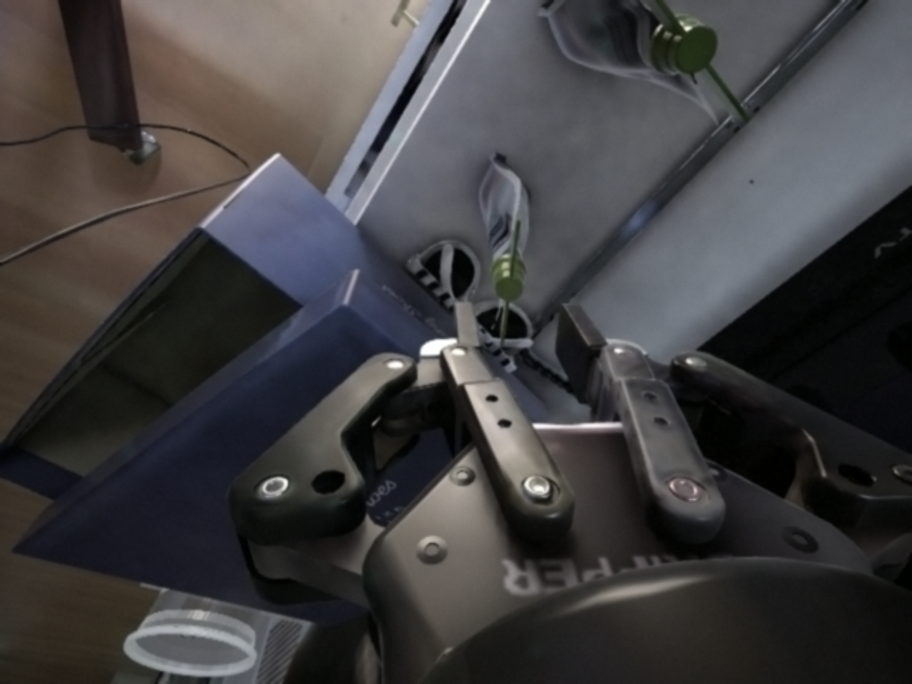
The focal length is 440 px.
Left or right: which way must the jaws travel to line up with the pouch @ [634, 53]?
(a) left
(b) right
b

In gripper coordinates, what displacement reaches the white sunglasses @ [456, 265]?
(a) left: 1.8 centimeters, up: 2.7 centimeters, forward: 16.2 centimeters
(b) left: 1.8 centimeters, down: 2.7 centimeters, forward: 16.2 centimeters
b

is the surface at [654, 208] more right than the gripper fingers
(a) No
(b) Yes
b

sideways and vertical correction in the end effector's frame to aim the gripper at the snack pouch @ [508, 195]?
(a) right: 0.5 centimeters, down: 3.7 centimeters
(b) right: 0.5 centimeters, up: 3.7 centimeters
b

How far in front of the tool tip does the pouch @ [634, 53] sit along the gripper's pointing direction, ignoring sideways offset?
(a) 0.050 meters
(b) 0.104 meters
a

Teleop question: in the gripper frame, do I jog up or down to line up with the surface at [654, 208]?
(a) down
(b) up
b

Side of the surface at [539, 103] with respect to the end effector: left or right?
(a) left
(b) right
b

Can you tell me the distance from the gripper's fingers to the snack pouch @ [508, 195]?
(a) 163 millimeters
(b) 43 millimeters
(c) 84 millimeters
c

